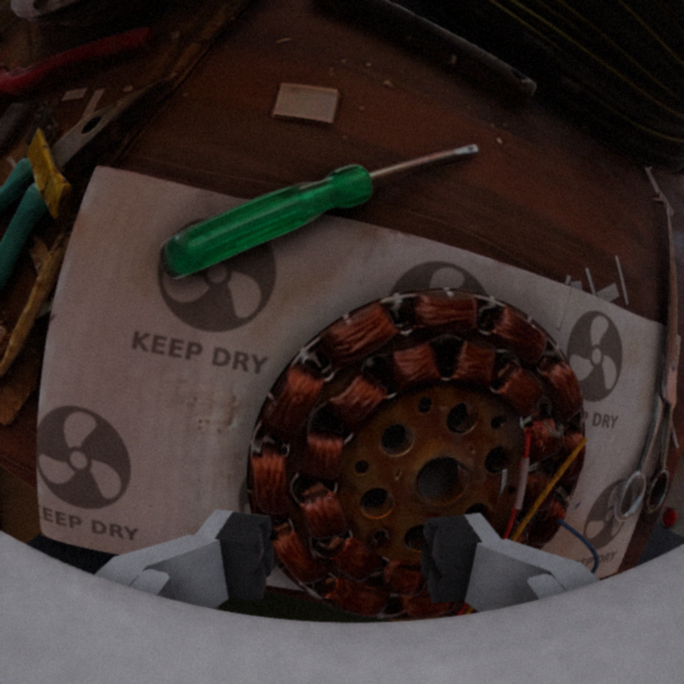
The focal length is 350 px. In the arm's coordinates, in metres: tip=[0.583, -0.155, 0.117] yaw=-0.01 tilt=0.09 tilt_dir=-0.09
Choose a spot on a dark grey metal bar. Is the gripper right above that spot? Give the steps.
Dark grey metal bar: pixel (436, 36)
Where the gripper would land: (340, 499)
Gap right in the picture ≈ 0.042 m
Gap up in the picture ≈ 0.197 m
Picture right, in the arm's axes = (cos(yaw), sin(yaw)) = (cos(-0.01), sin(-0.01)) = (1.000, -0.010)
Picture up, in the arm's axes = (-sin(yaw), cos(yaw)) = (0.010, 1.000)
Move = gap right × picture right + gap up × picture up = 0.042 × (1.000, -0.010) + 0.197 × (0.010, 1.000) = (0.044, 0.197) m
New position = tip + move = (0.583, -0.155) + (0.044, 0.197) = (0.627, 0.042) m
Length of the move = √(0.044² + 0.197²) = 0.202 m
Lined up (within 0.02 m)? 0.202 ≥ 0.02, so no
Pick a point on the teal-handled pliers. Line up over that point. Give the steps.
Teal-handled pliers: pixel (43, 172)
Where the gripper would land: (340, 499)
Gap right in the picture ≈ -0.128 m
Gap up in the picture ≈ 0.123 m
Picture right, in the arm's axes = (cos(yaw), sin(yaw)) = (cos(-0.01), sin(-0.01)) = (1.000, -0.010)
Picture up, in the arm's axes = (-sin(yaw), cos(yaw)) = (0.010, 1.000)
Move = gap right × picture right + gap up × picture up = -0.128 × (1.000, -0.010) + 0.123 × (0.010, 1.000) = (-0.127, 0.124) m
New position = tip + move = (0.583, -0.155) + (-0.127, 0.124) = (0.456, -0.031) m
Length of the move = √((-0.127)² + 0.124²) = 0.177 m
Lined up before the move (within 0.02 m)? 0.177 ≥ 0.02, so no
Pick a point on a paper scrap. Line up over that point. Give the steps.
Paper scrap: pixel (305, 98)
Where the gripper would land: (340, 499)
Gap right in the picture ≈ -0.017 m
Gap up in the picture ≈ 0.156 m
Picture right, in the arm's axes = (cos(yaw), sin(yaw)) = (cos(-0.01), sin(-0.01)) = (1.000, -0.010)
Picture up, in the arm's axes = (-sin(yaw), cos(yaw)) = (0.010, 1.000)
Move = gap right × picture right + gap up × picture up = -0.017 × (1.000, -0.010) + 0.156 × (0.010, 1.000) = (-0.015, 0.156) m
New position = tip + move = (0.583, -0.155) + (-0.015, 0.156) = (0.568, 0.001) m
Length of the move = √((-0.015)² + 0.156²) = 0.157 m
Lined up before the move (within 0.02 m)? 0.157 ≥ 0.02, so no
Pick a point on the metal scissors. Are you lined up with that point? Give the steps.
Metal scissors: pixel (670, 346)
Where the gripper would land: (340, 499)
Gap right in the picture ≈ 0.180 m
Gap up in the picture ≈ 0.053 m
Picture right, in the arm's axes = (cos(yaw), sin(yaw)) = (cos(-0.01), sin(-0.01)) = (1.000, -0.010)
Picture up, in the arm's axes = (-sin(yaw), cos(yaw)) = (0.010, 1.000)
Move = gap right × picture right + gap up × picture up = 0.180 × (1.000, -0.010) + 0.053 × (0.010, 1.000) = (0.181, 0.051) m
New position = tip + move = (0.583, -0.155) + (0.181, 0.051) = (0.764, -0.104) m
Length of the move = √(0.181² + 0.051²) = 0.188 m
Lined up (within 0.02 m)? 0.188 ≥ 0.02, so no
